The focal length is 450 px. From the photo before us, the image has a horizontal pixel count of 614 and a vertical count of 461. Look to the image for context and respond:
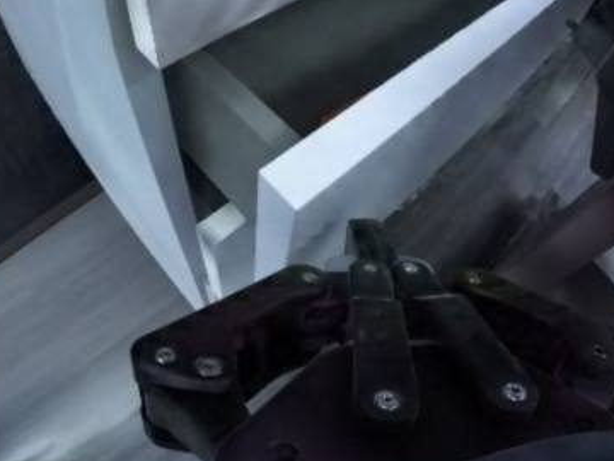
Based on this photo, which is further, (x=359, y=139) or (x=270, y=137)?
(x=270, y=137)

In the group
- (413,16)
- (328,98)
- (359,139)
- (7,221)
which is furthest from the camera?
(7,221)

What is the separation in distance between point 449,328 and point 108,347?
2.463 feet

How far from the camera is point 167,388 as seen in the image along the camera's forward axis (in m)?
0.085

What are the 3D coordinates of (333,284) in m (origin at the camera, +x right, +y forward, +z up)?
(0.008, 0.132, -0.016)

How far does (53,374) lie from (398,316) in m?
0.782

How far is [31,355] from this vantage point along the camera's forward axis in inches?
27.02

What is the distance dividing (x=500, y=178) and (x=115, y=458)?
0.967m

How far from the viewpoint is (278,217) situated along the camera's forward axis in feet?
0.485

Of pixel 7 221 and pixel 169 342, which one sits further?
pixel 7 221

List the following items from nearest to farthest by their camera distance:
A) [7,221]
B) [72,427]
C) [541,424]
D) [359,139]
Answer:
1. [541,424]
2. [359,139]
3. [72,427]
4. [7,221]

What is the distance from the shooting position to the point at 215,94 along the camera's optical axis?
177 mm

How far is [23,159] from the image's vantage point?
84.5 centimetres

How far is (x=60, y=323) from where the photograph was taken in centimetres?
72.1

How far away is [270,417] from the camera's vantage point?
0.253 feet

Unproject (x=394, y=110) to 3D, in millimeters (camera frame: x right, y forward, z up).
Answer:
(32, 154, 42)

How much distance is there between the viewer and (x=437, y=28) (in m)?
0.324

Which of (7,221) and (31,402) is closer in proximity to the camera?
(31,402)

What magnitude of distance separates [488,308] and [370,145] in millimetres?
65

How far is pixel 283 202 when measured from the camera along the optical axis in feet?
0.447

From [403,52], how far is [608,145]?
0.581 feet

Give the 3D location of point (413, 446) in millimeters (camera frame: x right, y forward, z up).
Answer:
(19, 72, -39)

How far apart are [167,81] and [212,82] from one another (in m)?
0.048
